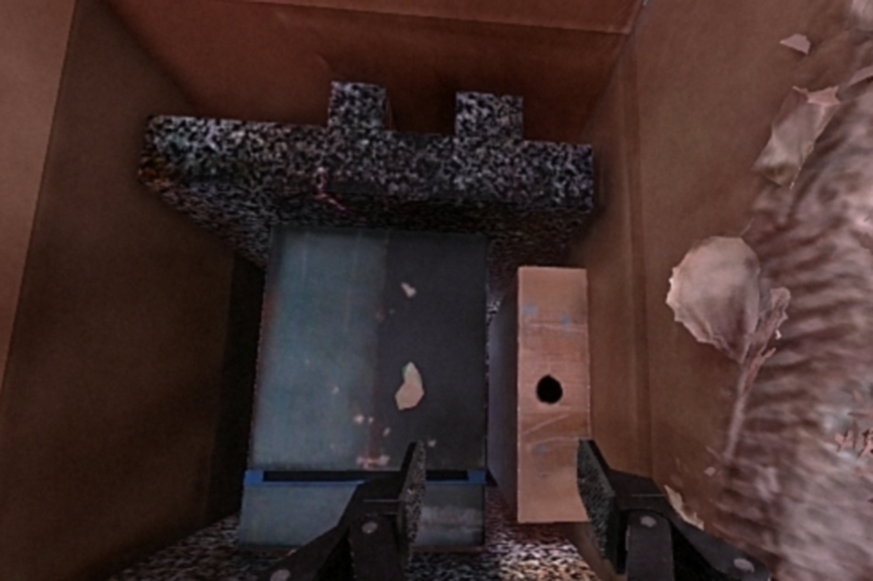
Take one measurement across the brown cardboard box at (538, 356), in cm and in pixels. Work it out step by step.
Physical size ≈ 17.8 cm
Opposite edges: (538, 267), (538, 521)
Size in the image = 521 − 267 = 254 px
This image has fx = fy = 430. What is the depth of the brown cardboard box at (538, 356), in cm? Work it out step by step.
Depth = focal length × physical size ÷ size in the image = 430 × 17.8 ÷ 254 = 30.1 cm
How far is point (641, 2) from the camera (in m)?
0.232
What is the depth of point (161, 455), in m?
0.289
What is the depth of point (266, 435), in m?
0.300
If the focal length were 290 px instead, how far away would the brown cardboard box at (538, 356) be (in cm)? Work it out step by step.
Depth = focal length × physical size ÷ size in the image = 290 × 17.8 ÷ 254 = 20.3 cm
